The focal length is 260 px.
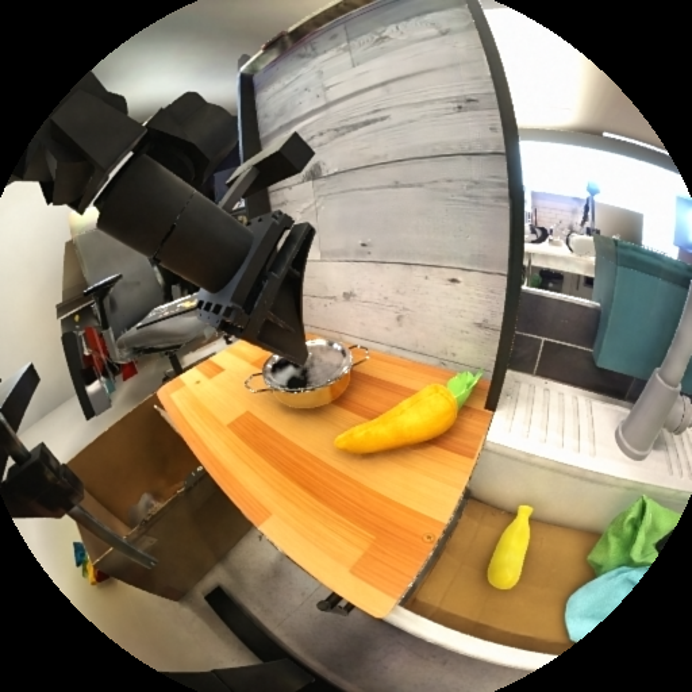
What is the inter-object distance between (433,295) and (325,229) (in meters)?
0.161

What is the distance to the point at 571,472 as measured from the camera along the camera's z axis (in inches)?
5.56

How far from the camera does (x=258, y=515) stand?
154 millimetres

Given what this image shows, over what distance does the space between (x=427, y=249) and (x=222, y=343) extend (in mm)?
1921

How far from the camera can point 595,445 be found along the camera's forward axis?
0.472 feet

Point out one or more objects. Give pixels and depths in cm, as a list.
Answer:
- yellow toy vegetable [402,421]: 18.8 cm
- silver pot [304,400]: 24.3 cm
- yellow banana [510,556]: 13.5 cm

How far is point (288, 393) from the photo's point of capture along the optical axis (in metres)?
0.241

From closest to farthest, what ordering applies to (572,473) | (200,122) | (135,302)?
(200,122)
(572,473)
(135,302)

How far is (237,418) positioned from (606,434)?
1.249 feet

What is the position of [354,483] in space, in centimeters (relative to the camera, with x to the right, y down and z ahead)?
(0.7, 10.3, 17.6)

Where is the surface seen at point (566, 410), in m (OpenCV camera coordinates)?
(0.224, 0.065, 0.190)

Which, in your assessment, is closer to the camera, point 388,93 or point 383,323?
point 388,93

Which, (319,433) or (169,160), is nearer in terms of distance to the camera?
(169,160)

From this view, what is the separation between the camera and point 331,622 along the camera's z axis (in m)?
0.365

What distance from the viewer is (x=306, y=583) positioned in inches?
18.43

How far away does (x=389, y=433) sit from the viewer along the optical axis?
0.612ft

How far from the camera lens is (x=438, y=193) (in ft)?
0.673

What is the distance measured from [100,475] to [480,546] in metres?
0.962
